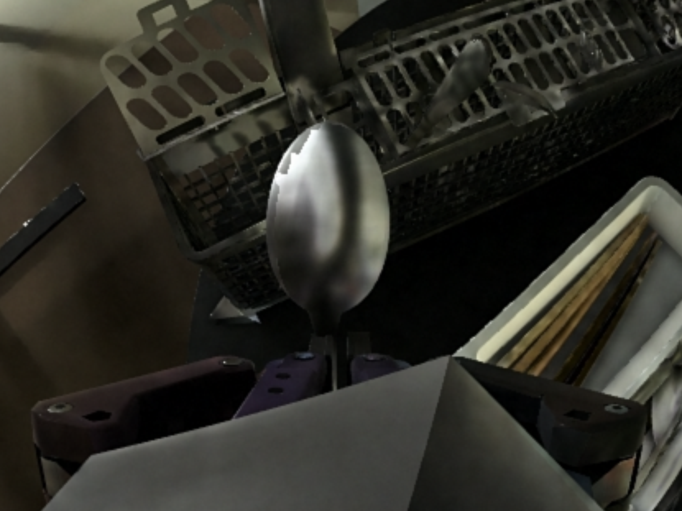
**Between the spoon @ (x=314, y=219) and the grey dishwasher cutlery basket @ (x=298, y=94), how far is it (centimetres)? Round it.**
17

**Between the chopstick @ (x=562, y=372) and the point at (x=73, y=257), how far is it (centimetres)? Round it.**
131

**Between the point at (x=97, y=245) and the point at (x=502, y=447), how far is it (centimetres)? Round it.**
144

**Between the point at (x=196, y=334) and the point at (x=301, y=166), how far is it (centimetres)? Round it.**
28

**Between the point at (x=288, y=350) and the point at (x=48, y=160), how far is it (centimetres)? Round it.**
145

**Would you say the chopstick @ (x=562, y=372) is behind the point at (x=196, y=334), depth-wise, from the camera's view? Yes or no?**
no

